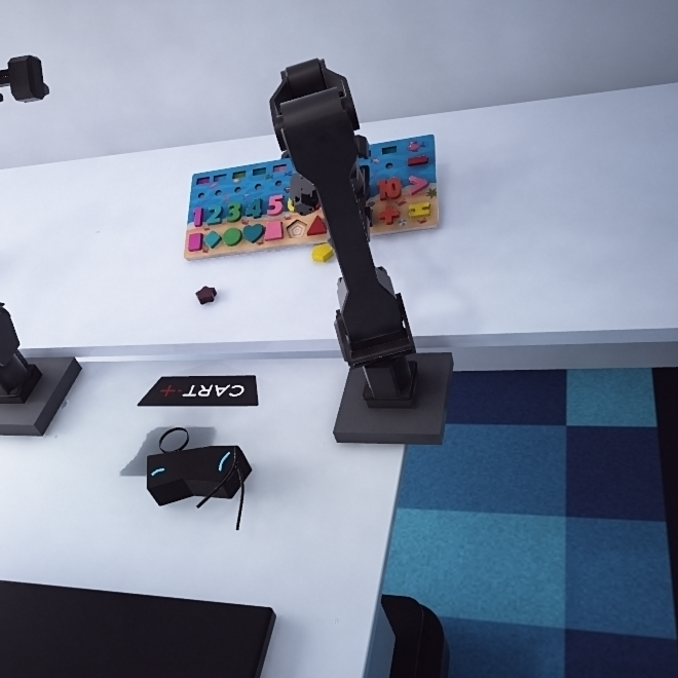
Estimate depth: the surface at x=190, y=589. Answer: 0.90 m
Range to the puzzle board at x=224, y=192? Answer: 1.33 m
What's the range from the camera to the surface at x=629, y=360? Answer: 1.88 m
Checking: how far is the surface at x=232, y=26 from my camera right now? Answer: 1.46 m
